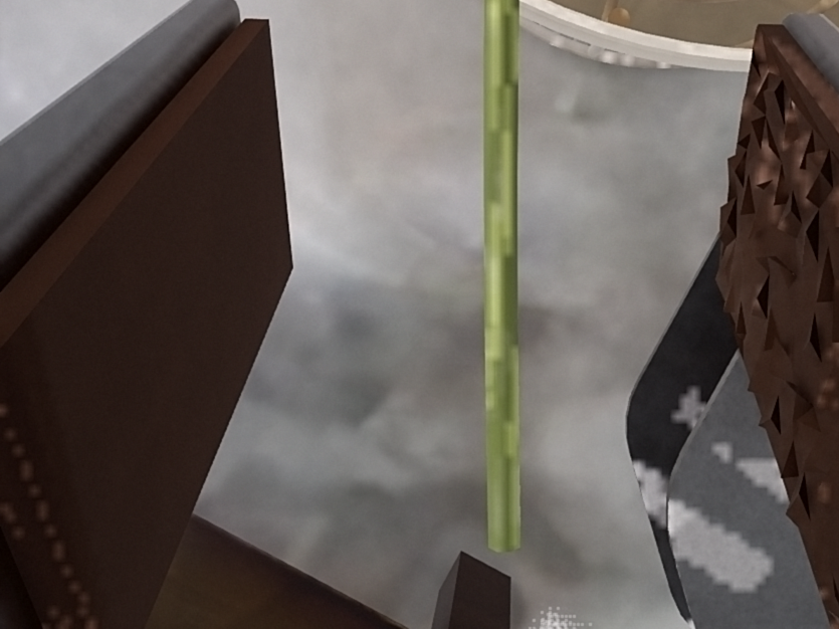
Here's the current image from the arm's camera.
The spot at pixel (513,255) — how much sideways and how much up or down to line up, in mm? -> right: 0, down: 25
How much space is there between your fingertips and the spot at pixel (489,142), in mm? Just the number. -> 32
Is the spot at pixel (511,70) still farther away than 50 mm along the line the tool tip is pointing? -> no
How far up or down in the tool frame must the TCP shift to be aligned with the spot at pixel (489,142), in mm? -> down: 12
